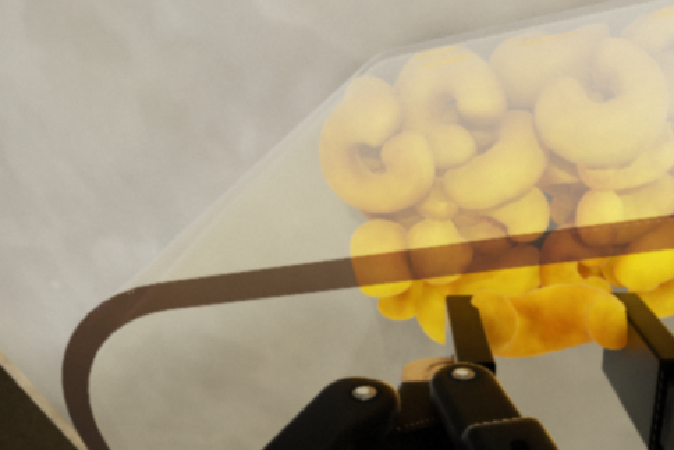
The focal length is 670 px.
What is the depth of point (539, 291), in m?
0.170
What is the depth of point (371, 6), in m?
0.208
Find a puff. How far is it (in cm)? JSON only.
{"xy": [520, 325], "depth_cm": 16.7}
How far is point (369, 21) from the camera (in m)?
0.210
